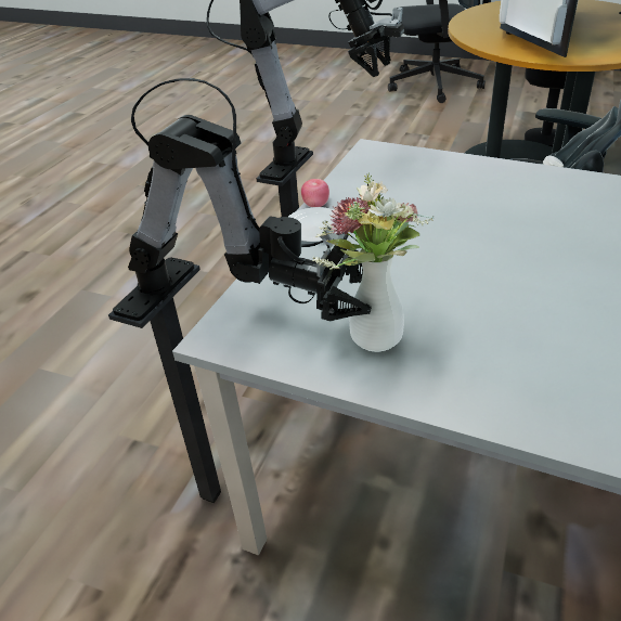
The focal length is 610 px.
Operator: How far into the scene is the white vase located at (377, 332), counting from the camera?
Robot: 1.08 m
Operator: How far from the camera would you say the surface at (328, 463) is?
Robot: 1.85 m
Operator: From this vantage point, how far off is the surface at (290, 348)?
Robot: 1.16 m
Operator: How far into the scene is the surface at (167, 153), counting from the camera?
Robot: 1.01 m
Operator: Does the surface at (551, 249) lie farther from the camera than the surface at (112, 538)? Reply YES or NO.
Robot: NO
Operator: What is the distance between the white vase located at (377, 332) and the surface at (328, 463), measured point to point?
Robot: 0.87 m
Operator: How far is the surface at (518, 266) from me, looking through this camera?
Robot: 1.31 m
